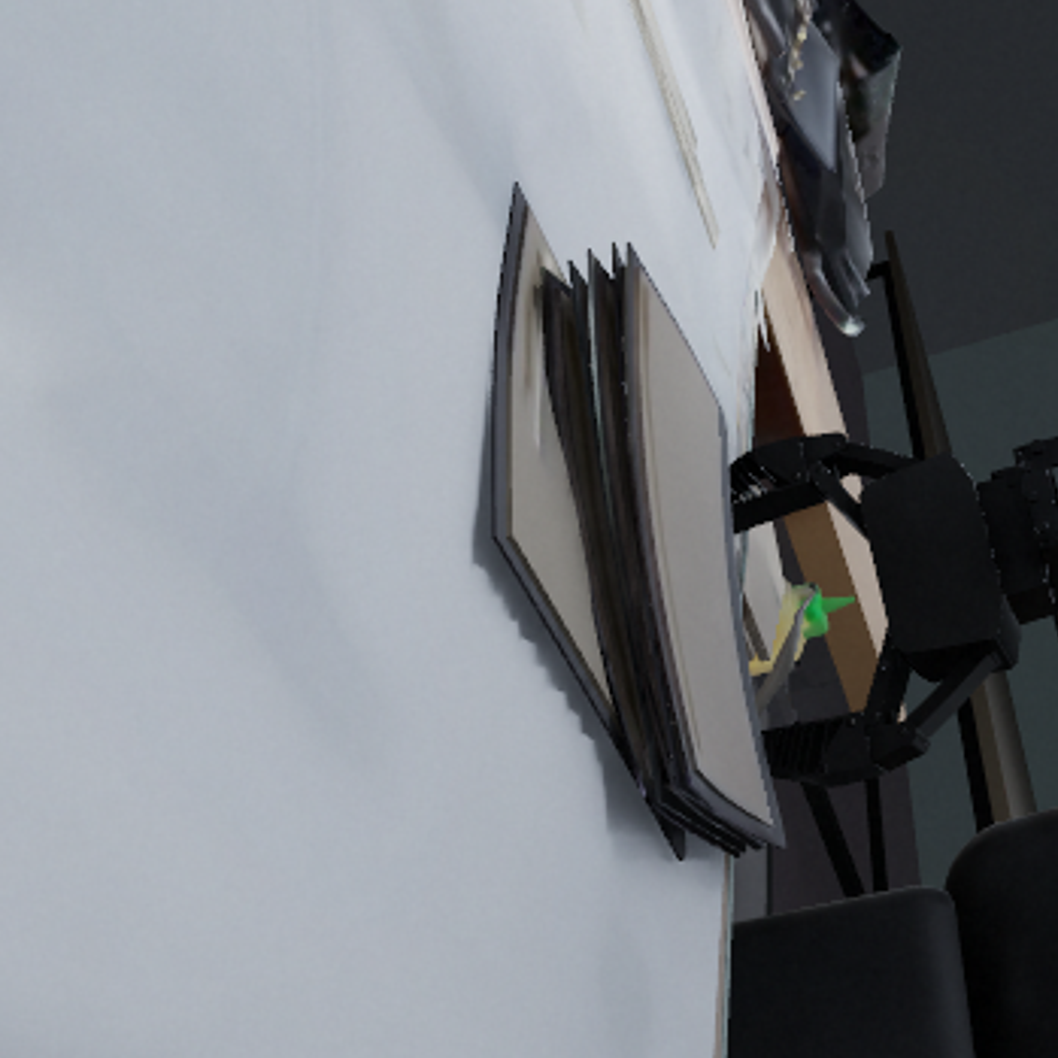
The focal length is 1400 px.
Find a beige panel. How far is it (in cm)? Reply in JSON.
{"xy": [701, 662], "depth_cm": 47.1}
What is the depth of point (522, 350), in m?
0.443
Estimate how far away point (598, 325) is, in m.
0.463
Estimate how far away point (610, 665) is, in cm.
43.5
